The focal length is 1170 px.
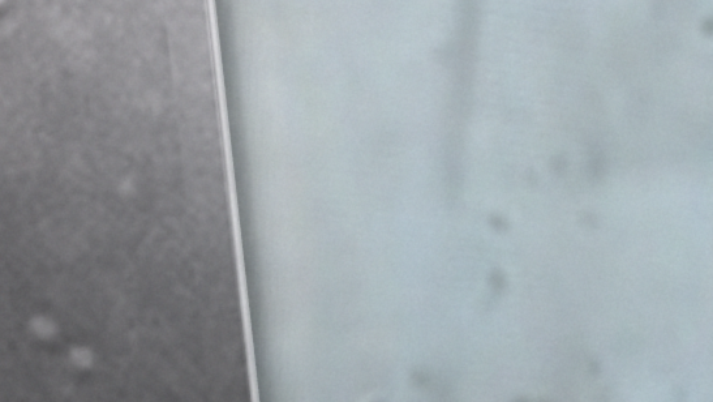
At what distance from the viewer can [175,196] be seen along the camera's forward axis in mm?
115

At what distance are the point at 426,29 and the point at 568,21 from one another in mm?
15

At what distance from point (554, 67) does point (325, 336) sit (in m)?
0.037

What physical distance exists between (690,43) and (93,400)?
0.233 ft

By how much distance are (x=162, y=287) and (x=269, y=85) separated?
0.023m

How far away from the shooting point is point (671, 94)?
0.122 meters

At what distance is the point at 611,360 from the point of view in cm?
12.4

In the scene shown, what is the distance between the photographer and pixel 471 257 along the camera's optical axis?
122 millimetres

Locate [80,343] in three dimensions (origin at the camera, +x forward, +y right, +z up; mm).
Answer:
(115, -27, -14)

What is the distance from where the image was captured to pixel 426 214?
12.2 cm

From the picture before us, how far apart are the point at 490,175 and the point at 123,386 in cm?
4.3

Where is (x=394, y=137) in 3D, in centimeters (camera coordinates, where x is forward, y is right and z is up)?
(12.1, 0.4, 0.7)

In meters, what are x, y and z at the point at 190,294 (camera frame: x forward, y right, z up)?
(0.115, -0.016, -0.009)

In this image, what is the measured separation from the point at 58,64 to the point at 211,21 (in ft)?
0.051

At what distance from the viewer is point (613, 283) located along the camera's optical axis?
12.4cm

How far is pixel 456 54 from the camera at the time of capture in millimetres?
121

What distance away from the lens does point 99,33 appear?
0.113 metres

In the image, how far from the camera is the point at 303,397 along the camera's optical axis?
12.3 cm
